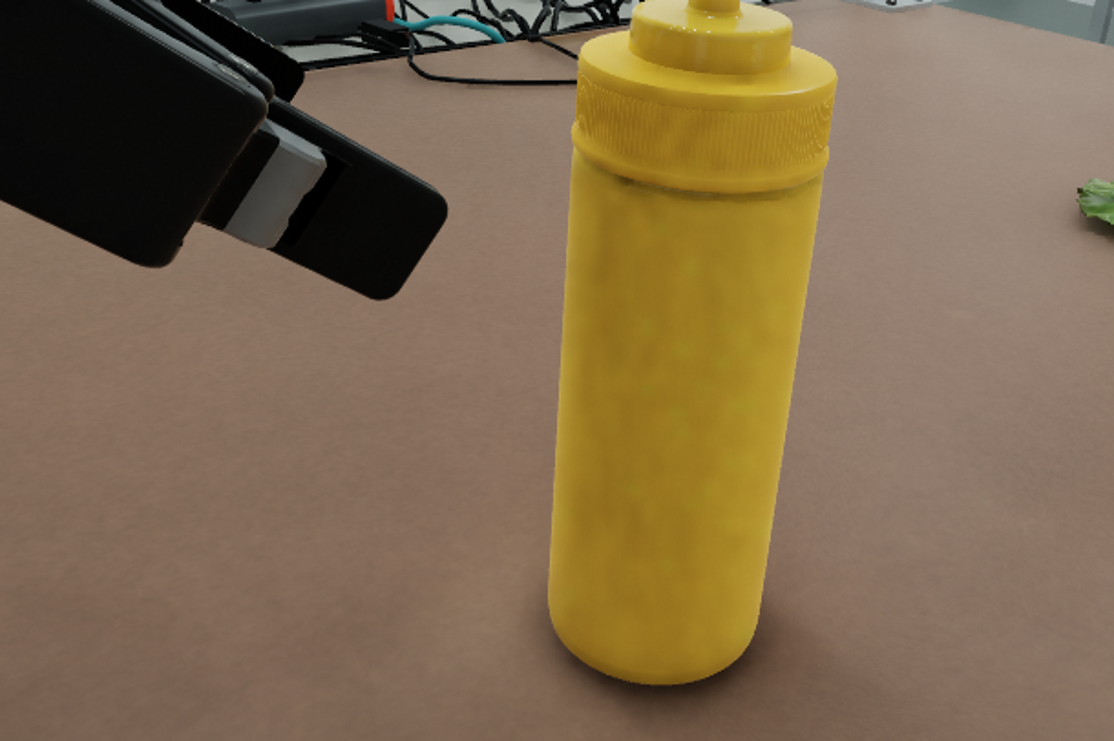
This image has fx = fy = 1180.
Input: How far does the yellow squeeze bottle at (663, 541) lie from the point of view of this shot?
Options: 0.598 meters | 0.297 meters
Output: 0.297 meters
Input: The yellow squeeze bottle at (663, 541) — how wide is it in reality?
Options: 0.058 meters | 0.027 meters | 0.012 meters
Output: 0.058 meters
